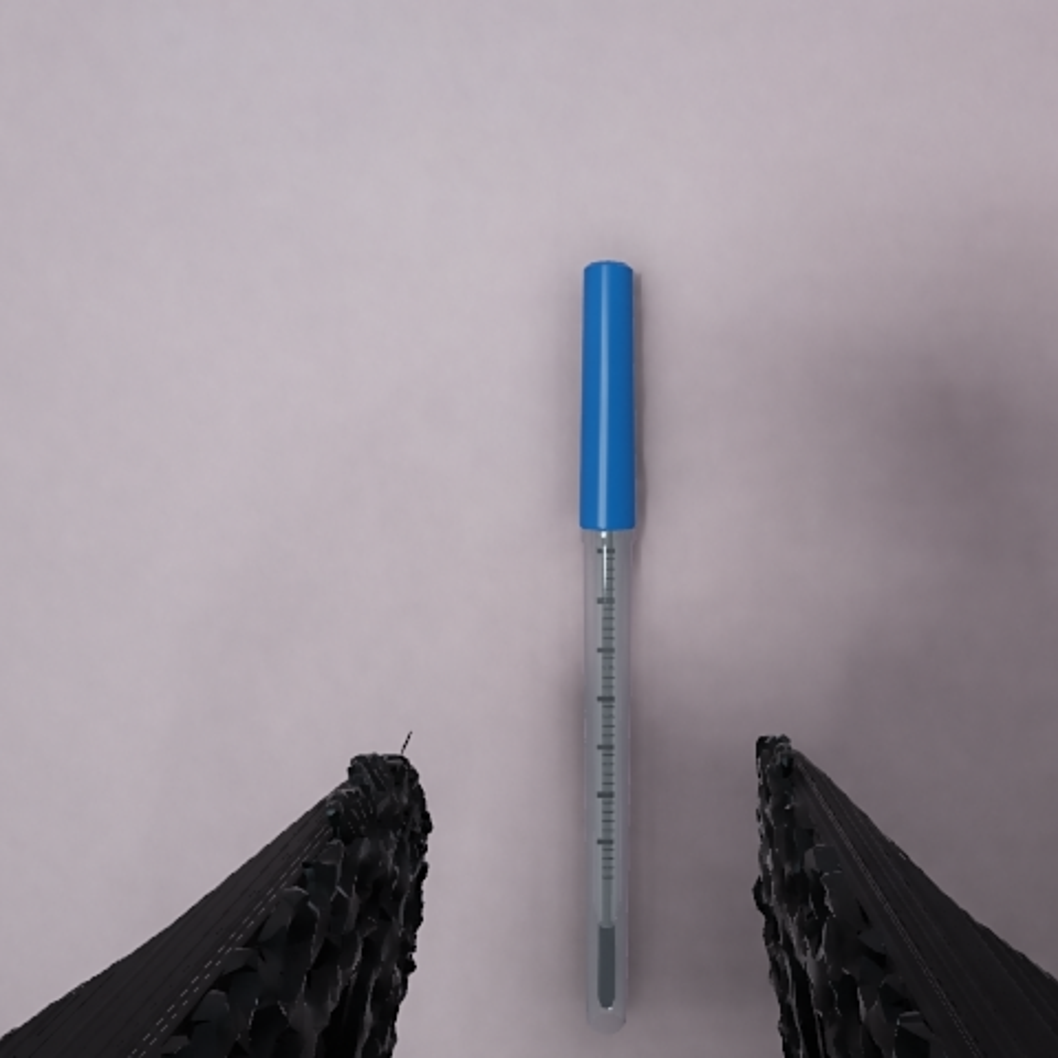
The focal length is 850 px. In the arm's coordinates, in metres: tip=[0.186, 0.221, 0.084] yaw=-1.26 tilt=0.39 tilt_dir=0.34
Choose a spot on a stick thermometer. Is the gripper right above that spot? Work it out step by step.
Stick thermometer: at (609, 466)
Where the gripper would land: (602, 689)
Offset right in the image: about 0.002 m
Offset up in the image: about 0.035 m
Image right, in the arm's axes = (cos(yaw), sin(yaw)) = (cos(-1.26), sin(-1.26)) = (0.306, -0.952)
Image up, in the arm's axes = (-sin(yaw), cos(yaw)) = (0.952, 0.306)
Move = offset right * image right + offset up * image up = 0.002 * (0.306, -0.952) + 0.035 * (0.952, 0.306) = (0.034, 0.009) m
Target = tip + move = (0.186, 0.221) + (0.034, 0.009) = (0.220, 0.230) m
Distance to move = sqrt(0.034^2 + 0.009^2) = 0.035 m
Lined up (within 0.02 m)? 0.035 >= 0.02, so no
